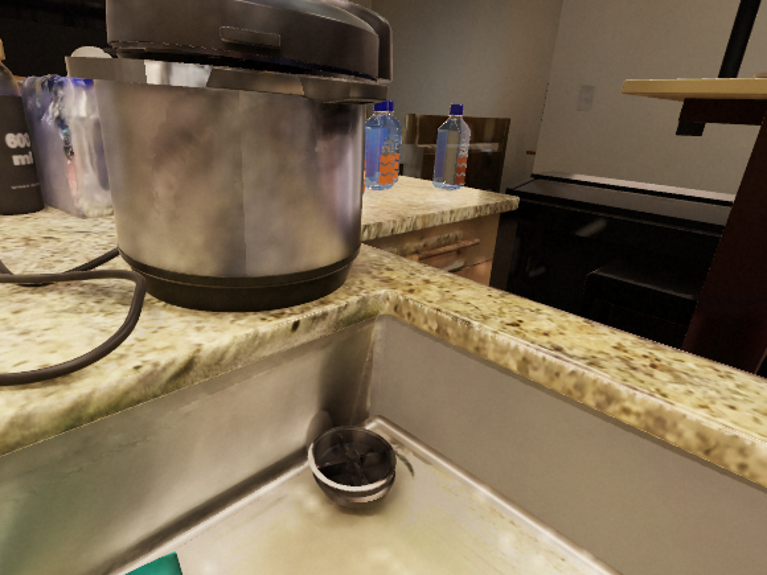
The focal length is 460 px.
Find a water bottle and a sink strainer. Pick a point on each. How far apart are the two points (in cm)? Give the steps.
Water bottle: pixel (454, 176), depth ≈ 103.7 cm
Sink strainer: pixel (353, 454), depth ≈ 41.5 cm
Difference in the image plane ≈ 45.8 cm
Depth difference = 103.7 − 41.5 = 62.2 cm
Distance = √(difference in the image plane² + depth difference²) = √(45.8² + 62.2²) = 77.2 cm
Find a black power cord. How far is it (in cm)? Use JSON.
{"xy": [136, 309], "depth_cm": 32.6}
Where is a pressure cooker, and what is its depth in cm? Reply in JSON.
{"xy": [251, 175], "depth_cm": 33.6}
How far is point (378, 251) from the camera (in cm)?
57.4
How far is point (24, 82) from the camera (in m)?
0.670
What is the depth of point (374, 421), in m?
0.504
